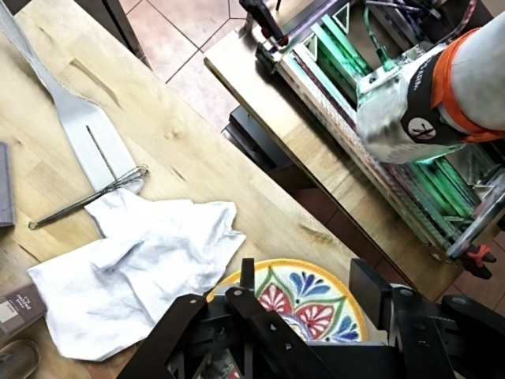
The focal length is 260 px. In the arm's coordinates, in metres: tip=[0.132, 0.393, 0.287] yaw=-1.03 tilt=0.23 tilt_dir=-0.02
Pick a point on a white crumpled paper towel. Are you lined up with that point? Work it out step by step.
White crumpled paper towel: pixel (179, 257)
Where the gripper would land: (251, 229)
Gap right in the image: about -0.101 m
Gap up in the image: about -0.035 m
Image right, in the arm's axes = (cos(yaw), sin(yaw)) = (cos(-1.03), sin(-1.03)) = (0.515, -0.857)
Image up, in the arm's axes = (-sin(yaw), cos(yaw)) = (0.857, 0.515)
Move = gap right * image right + gap up * image up = -0.101 * (0.515, -0.857) + (-0.035) * (0.857, 0.515) = (-0.082, 0.069) m
Goal = tip + move = (0.132, 0.393) + (-0.082, 0.069) = (0.050, 0.462) m
Distance to move = sqrt((-0.082)^2 + 0.069^2) = 0.107 m
Lined up (within 0.02 m)? 0.107 >= 0.02, so no
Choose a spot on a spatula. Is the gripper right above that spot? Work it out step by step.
Spatula: pixel (119, 161)
Where the gripper would land: (251, 229)
Gap right in the image: about -0.188 m
Gap up in the image: about 0.097 m
Image right, in the arm's axes = (cos(yaw), sin(yaw)) = (cos(-1.03), sin(-1.03)) = (0.515, -0.857)
Image up, in the arm's axes = (-sin(yaw), cos(yaw)) = (0.857, 0.515)
Move = gap right * image right + gap up * image up = -0.188 * (0.515, -0.857) + 0.097 * (0.857, 0.515) = (-0.014, 0.211) m
Goal = tip + move = (0.132, 0.393) + (-0.014, 0.211) = (0.118, 0.604) m
Distance to move = sqrt((-0.014)^2 + 0.211^2) = 0.211 m
Lined up (within 0.02 m)? 0.211 >= 0.02, so no
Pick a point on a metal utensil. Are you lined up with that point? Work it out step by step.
Metal utensil: pixel (82, 202)
Where the gripper would land: (251, 229)
Gap right in the image: about -0.230 m
Gap up in the image: about 0.039 m
Image right, in the arm's axes = (cos(yaw), sin(yaw)) = (cos(-1.03), sin(-1.03)) = (0.515, -0.857)
Image up, in the arm's axes = (-sin(yaw), cos(yaw)) = (0.857, 0.515)
Move = gap right * image right + gap up * image up = -0.230 * (0.515, -0.857) + 0.039 * (0.857, 0.515) = (-0.085, 0.217) m
Goal = tip + move = (0.132, 0.393) + (-0.085, 0.217) = (0.047, 0.610) m
Distance to move = sqrt((-0.085)^2 + 0.217^2) = 0.233 m
Lined up (within 0.02 m)? 0.233 >= 0.02, so no
